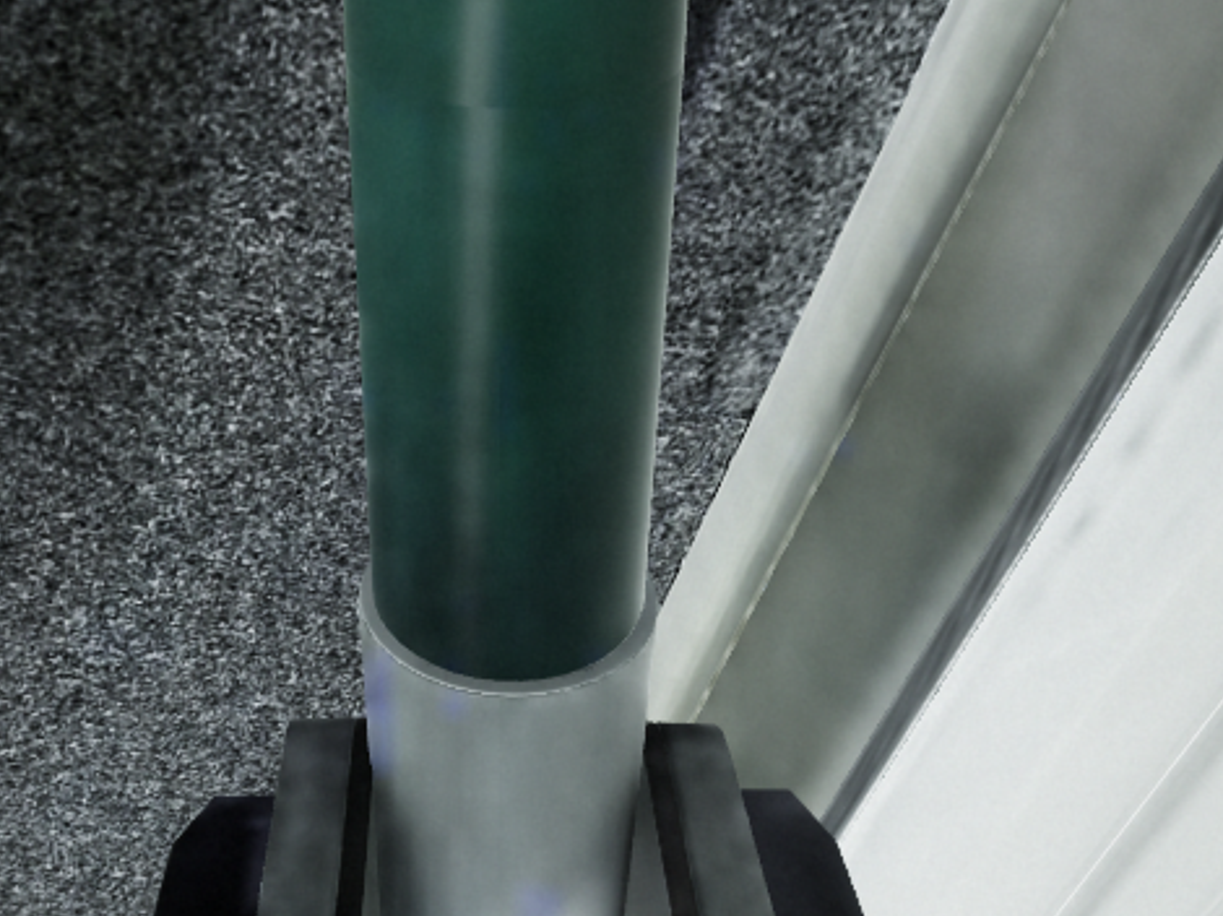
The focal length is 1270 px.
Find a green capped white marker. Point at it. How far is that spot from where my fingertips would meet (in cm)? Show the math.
Where the fingertips would meet: at (497, 811), depth: about 9.8 cm
Green capped white marker: at (511, 873), depth: about 8.2 cm
Forward = object depth - fingertip depth = 8.2 - 9.8 = -1.6 cm
Right of the fingertips: about 0.0 cm
Down from the fingertips: about -0.1 cm
Total distance = sqrt(forward^2 + right^2 + down^2) = sqrt((-1.6)^2 + 0.0^2 + (-0.1)^2) = 1.6 cm
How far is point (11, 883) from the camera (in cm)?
116.7
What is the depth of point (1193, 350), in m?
0.20
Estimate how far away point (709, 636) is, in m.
1.02
